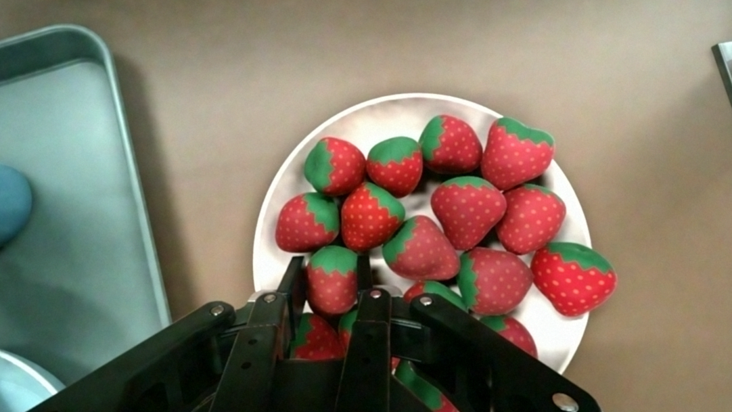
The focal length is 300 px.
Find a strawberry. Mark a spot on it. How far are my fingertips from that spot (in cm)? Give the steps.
Where the fingertips would meet: pixel (331, 275), depth ~ 16.1 cm
Strawberry: pixel (334, 275), depth ~ 14.1 cm
Forward = object depth - fingertip depth = 14.1 - 16.1 = -2.0 cm
Right of the fingertips ~ 0.3 cm
Down from the fingertips ~ -0.6 cm
Distance = sqrt(forward**2 + right**2 + down**2) = sqrt((-2.0)**2 + 0.3**2 + (-0.6)**2) = 2.1 cm
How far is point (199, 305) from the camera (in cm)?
17.8
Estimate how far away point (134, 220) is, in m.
0.18
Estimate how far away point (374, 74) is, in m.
0.20
